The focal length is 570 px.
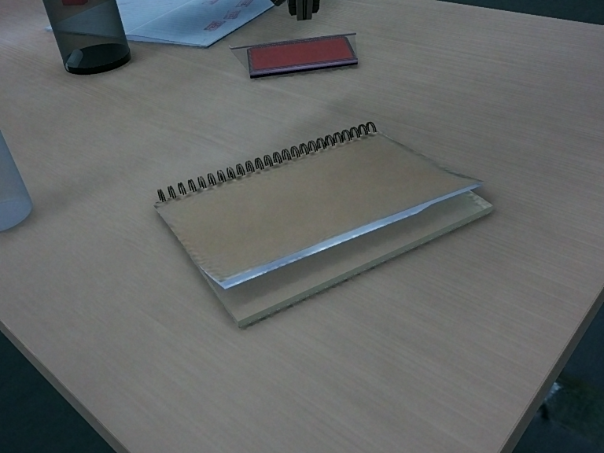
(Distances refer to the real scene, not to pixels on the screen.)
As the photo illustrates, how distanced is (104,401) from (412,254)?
8.32 inches

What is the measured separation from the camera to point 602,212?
0.41 meters

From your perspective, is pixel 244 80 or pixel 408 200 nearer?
pixel 408 200

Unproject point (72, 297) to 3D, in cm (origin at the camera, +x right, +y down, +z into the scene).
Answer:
(-15.2, 4.7, 38.0)

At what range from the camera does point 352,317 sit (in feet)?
1.13

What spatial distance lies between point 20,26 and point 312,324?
79.4 centimetres

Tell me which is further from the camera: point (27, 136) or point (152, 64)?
point (152, 64)

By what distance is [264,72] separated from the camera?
2.104ft

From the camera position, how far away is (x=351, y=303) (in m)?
0.35

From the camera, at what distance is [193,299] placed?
0.37 m

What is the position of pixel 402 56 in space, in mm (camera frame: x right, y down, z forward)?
(117, -198, 666)

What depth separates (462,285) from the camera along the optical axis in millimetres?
359

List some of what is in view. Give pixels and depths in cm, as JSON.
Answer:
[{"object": "brown spiral notebook", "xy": [279, 260], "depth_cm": 36.3}, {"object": "black pen holder", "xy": [86, 44], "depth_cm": 67.7}]

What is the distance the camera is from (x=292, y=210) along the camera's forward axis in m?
0.42

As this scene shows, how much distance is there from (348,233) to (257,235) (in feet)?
0.21

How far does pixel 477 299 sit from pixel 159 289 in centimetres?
20.4

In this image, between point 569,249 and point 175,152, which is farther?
point 175,152

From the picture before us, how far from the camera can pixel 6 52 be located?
2.605ft
